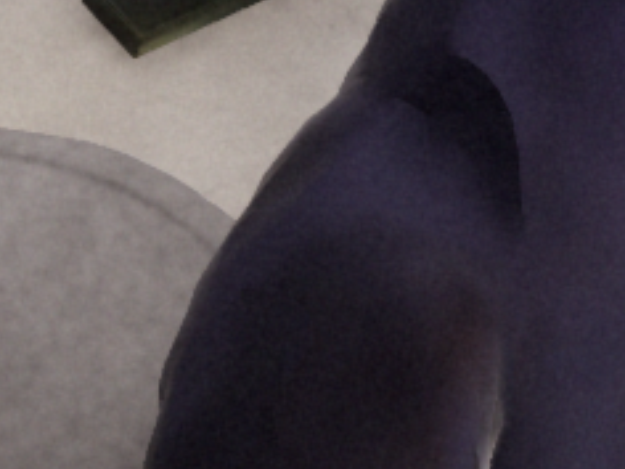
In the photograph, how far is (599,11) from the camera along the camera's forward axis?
0.690 m

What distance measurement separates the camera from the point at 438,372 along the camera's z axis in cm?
61.0

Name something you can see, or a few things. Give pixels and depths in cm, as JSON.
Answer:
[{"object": "navy jacket", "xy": [610, 115], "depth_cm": 68.8}]

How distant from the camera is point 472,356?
63.5 cm

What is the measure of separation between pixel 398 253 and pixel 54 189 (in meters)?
0.213

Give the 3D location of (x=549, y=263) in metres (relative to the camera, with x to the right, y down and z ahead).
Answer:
(0.090, 0.011, 0.674)

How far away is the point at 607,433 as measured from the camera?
2.244 feet

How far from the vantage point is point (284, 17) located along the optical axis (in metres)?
1.526

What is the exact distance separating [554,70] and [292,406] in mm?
181

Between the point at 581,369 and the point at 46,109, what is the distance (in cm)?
79.0

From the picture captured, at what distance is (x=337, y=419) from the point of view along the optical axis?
57.8 centimetres

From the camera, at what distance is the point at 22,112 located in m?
1.384

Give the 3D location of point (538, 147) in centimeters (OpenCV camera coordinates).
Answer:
(8.5, -3.3, 67.2)

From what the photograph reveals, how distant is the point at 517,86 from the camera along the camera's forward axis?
2.212ft
